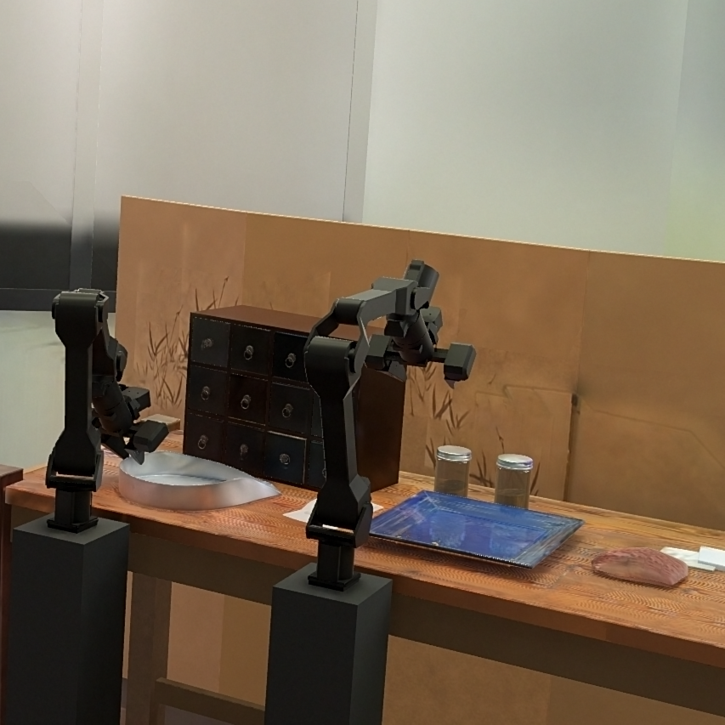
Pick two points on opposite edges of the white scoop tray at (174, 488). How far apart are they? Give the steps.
Actual size ≈ 30.5 cm
Edges: (119, 474), (282, 494)
Apparent size = √((282 - 119)² + (494 - 474)²) = 164 px
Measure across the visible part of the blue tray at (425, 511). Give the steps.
Actual size ≈ 31.3 cm
Edges: (382, 512), (559, 545)
Apparent size = √((559 - 382)² + (545 - 512)²) = 180 px
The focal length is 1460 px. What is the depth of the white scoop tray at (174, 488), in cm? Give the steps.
Distance from the camera = focal length · actual size / apparent size = 1460 · 30.5 / 164 = 271.5 cm
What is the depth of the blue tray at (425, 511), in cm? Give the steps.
Distance from the camera = focal length · actual size / apparent size = 1460 · 31.3 / 180 = 253.9 cm
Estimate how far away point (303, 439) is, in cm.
275.3
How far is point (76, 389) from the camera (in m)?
2.40
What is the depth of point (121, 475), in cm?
264.1
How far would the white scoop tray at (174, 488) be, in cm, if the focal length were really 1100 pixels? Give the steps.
Distance from the camera = focal length · actual size / apparent size = 1100 · 30.5 / 164 = 204.6 cm
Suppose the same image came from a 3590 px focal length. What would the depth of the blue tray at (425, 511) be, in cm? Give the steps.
Distance from the camera = focal length · actual size / apparent size = 3590 · 31.3 / 180 = 624.3 cm
